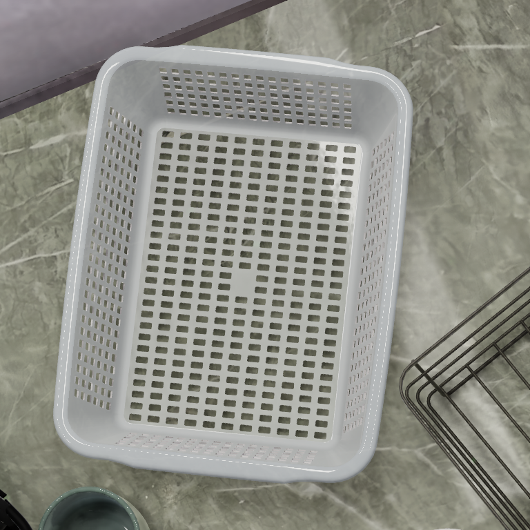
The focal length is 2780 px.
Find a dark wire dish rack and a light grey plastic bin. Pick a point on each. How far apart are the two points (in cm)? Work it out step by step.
Dark wire dish rack: pixel (514, 281), depth ≈ 225.2 cm
Light grey plastic bin: pixel (145, 101), depth ≈ 239.4 cm
Offset in the image plane ≈ 33.7 cm
Depth offset = 239.4 - 225.2 = 14.2 cm
Distance = sqrt(offset in the image plane^2 + depth offset^2) = sqrt(33.7^2 + 14.2^2) = 36.6 cm
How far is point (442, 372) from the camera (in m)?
2.309
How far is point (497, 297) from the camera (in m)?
2.260
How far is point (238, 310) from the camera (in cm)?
239.2
